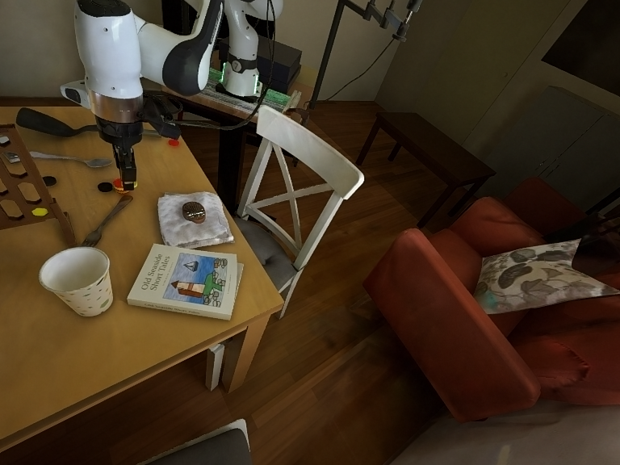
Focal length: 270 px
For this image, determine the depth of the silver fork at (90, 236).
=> It's 60.3cm away.
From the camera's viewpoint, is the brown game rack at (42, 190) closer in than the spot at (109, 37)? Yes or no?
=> No
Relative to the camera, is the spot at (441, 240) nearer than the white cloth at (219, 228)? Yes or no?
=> No
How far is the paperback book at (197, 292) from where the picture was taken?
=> I'd estimate 56.3cm.
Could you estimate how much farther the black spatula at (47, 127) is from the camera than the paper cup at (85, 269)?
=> Something like 25.6cm.
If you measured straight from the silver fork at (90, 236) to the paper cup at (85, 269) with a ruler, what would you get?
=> About 13.8cm apart.
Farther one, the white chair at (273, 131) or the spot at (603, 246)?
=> It's the spot at (603, 246).
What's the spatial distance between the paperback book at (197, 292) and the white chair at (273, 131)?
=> Close to 59.6cm.
